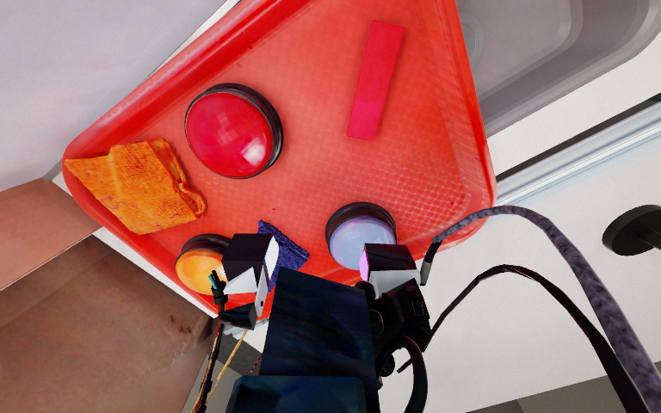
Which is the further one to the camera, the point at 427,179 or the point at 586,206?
the point at 586,206

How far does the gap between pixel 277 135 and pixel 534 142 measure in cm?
26.1

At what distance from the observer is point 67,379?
0.746 ft

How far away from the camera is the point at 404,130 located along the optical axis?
8.53 inches

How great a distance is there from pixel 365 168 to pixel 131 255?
1.052ft

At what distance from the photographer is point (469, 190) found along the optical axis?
0.246 m

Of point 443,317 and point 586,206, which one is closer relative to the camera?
point 443,317

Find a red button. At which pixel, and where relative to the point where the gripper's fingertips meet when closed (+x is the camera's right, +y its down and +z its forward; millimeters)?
(243,131), offset (-61, -88, 20)

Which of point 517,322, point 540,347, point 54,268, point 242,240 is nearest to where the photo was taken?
point 242,240

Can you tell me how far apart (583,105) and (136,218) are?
1.526 feet

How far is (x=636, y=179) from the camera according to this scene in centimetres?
26.1

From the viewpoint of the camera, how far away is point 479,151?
20.9cm

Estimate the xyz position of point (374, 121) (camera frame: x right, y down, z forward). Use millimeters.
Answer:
(38, -73, 199)

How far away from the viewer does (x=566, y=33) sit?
0.799 ft

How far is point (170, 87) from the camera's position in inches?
7.36

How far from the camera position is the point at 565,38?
245mm

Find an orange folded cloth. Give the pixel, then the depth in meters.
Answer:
[129, 181], 0.220 meters

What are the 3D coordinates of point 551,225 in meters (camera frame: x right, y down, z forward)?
(0.063, 0.006, 0.066)

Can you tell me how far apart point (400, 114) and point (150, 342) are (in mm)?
405

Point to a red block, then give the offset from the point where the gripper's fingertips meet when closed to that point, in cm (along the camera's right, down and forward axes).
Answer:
[382, 69], offset (4.8, -13.5, 1.9)
